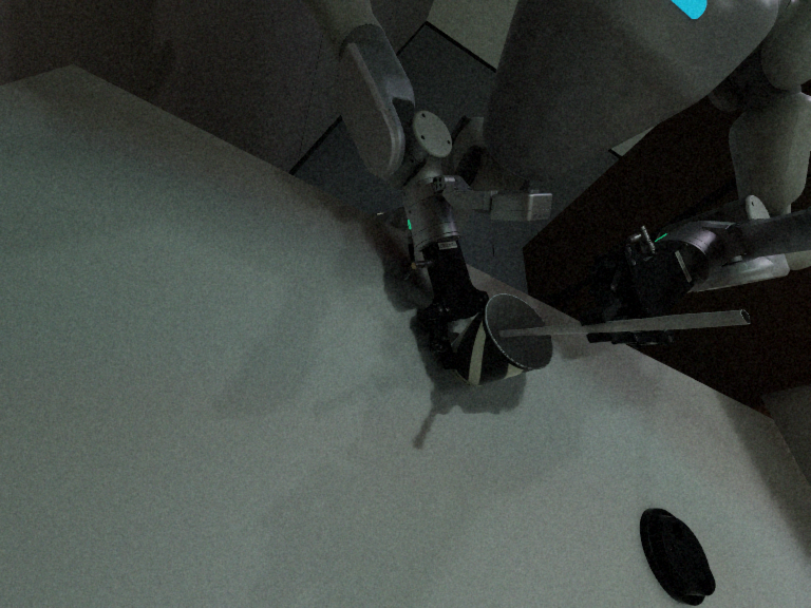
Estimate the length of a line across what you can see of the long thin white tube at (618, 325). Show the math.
Actual span ≈ 19.6 cm
Edges: (499, 334), (749, 316)
Span in pixels = √((749 − 499)² + (334 − 316)²) = 251 px
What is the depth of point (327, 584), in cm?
22.4
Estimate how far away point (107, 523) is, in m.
0.195
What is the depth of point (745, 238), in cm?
27.3
